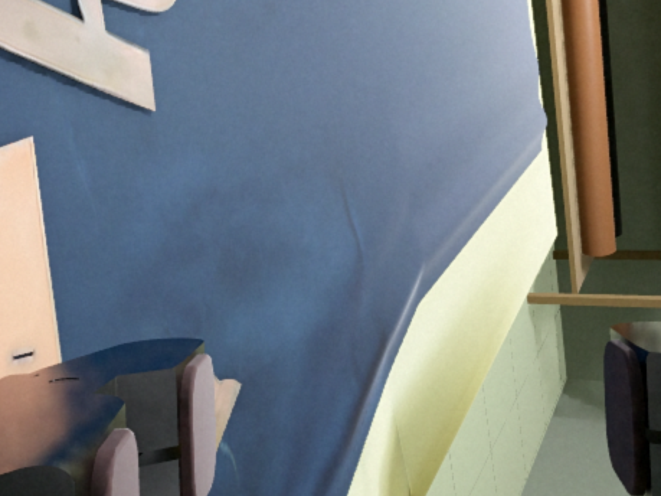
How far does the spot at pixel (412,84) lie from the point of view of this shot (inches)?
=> 22.3 in.
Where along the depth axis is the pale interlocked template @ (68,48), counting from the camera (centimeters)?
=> 28.5 cm.
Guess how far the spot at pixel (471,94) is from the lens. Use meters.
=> 0.674 m.
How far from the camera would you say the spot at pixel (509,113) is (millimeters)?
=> 774 mm.
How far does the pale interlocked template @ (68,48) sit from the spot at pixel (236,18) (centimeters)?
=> 11.1 cm.
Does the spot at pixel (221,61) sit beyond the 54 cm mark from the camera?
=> No.
